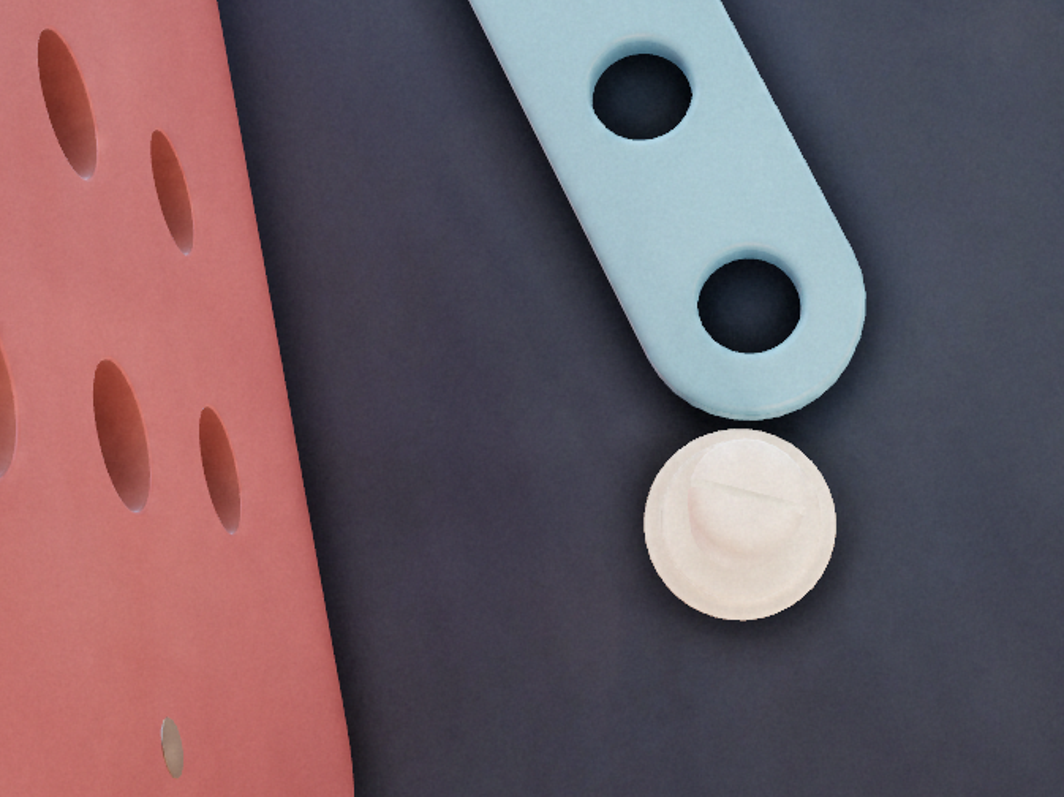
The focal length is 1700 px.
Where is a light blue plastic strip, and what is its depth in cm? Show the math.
Position in the image: (671, 222)
Edge pixels: (545, 153), (747, 52)
Size in pixels = sqrt((747 - 545)**2 + (153 - 52)**2) = 226 px
Physical size ~ 3.3 cm
Distance from the camera = focal length * physical size / size in pixels = 1700 * 3.3 / 226 = 24.8 cm
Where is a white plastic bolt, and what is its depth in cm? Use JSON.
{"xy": [715, 511], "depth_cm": 19.4}
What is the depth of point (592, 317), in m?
0.25
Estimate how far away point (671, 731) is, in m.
0.24
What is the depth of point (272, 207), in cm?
25.6
